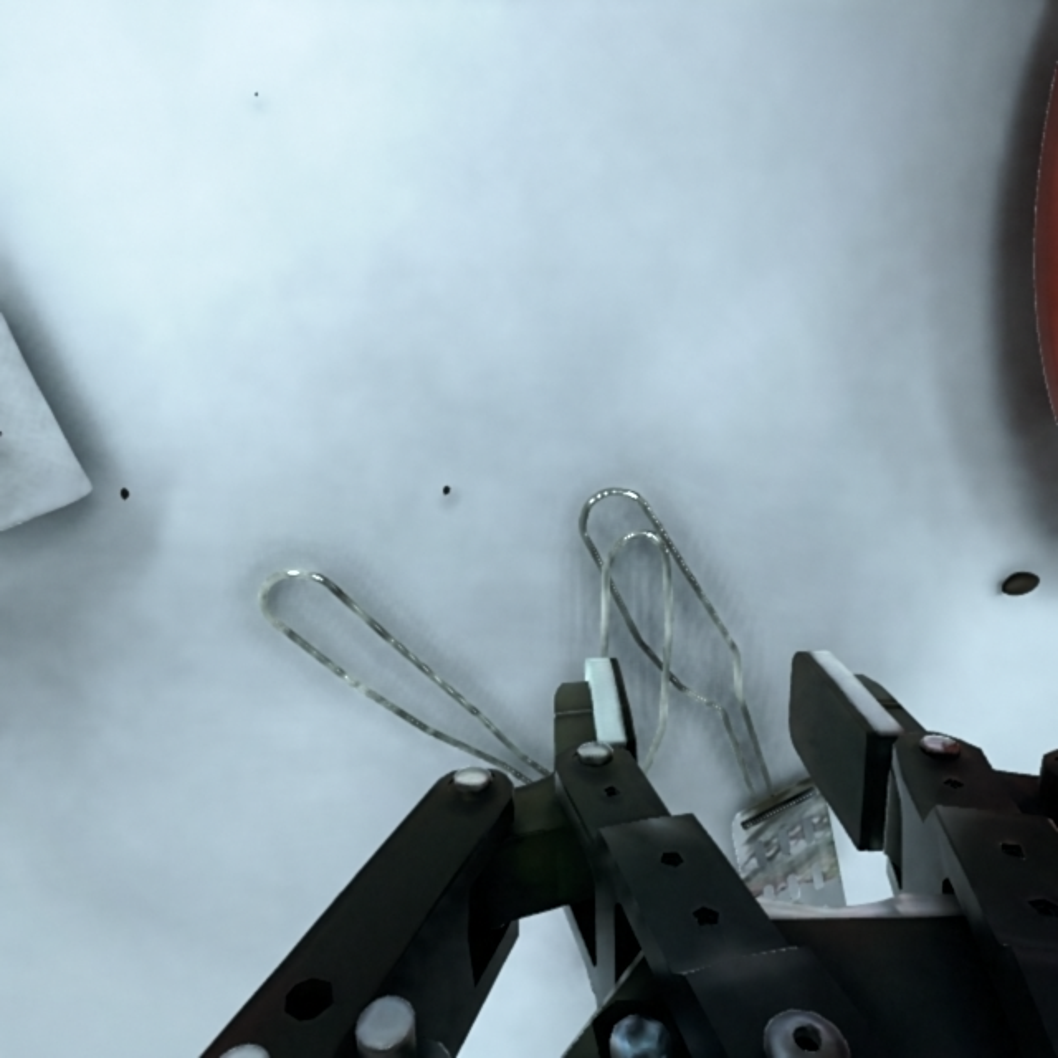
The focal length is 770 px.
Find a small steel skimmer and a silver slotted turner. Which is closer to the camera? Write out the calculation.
Small steel skimmer: at (660, 543), depth ≈ 17.7 cm
Silver slotted turner: at (822, 852), depth ≈ 23.2 cm
Depths: 17.7 < 23.2
Closer: small steel skimmer
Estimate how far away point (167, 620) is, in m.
0.17
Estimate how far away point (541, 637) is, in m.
0.19
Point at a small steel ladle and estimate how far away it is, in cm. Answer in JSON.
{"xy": [387, 703], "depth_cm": 18.6}
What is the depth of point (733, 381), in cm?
17.7
